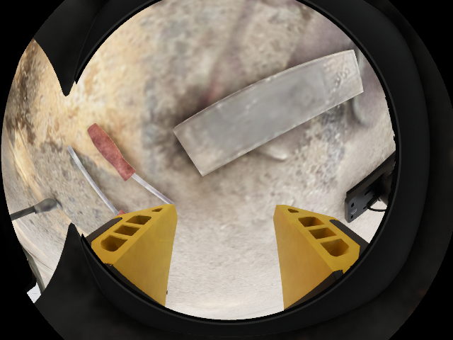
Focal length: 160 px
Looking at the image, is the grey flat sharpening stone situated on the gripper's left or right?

Right

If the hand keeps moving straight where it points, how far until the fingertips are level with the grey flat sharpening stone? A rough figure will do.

Around 6 centimetres

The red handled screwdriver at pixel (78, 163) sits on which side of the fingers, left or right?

Left

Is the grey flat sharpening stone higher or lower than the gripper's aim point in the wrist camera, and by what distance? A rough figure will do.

Up 6 centimetres

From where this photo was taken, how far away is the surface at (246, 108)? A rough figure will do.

Around 12 centimetres

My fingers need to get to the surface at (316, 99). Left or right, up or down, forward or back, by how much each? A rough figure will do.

Right 8 centimetres, then up 7 centimetres, then forward 6 centimetres

